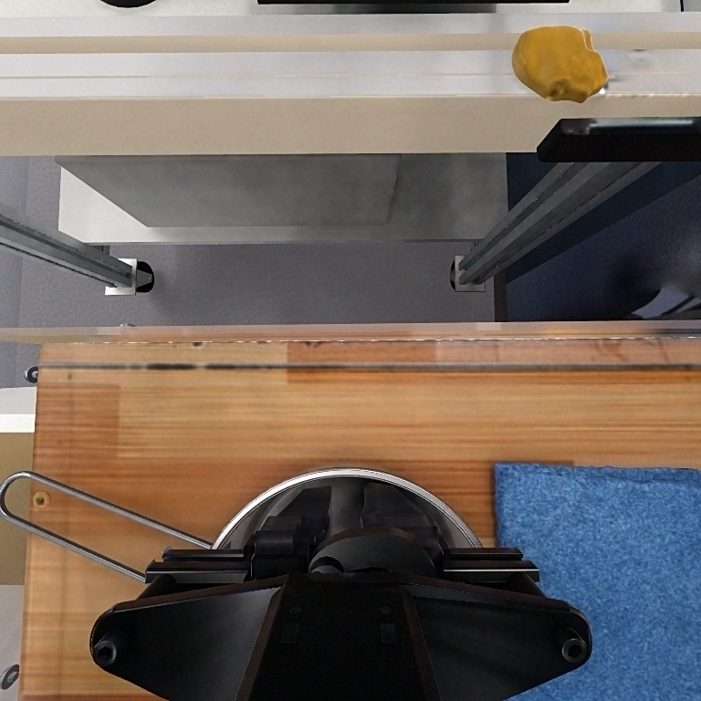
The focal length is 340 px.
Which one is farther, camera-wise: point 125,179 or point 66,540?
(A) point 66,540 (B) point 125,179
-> (B) point 125,179
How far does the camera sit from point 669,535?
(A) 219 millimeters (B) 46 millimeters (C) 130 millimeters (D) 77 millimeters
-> (C) 130 millimeters
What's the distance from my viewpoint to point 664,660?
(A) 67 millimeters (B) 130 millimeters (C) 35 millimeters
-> (B) 130 millimeters
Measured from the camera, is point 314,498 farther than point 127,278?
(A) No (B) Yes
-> (A) No
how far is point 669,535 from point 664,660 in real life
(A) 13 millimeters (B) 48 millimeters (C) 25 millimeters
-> (B) 48 millimeters
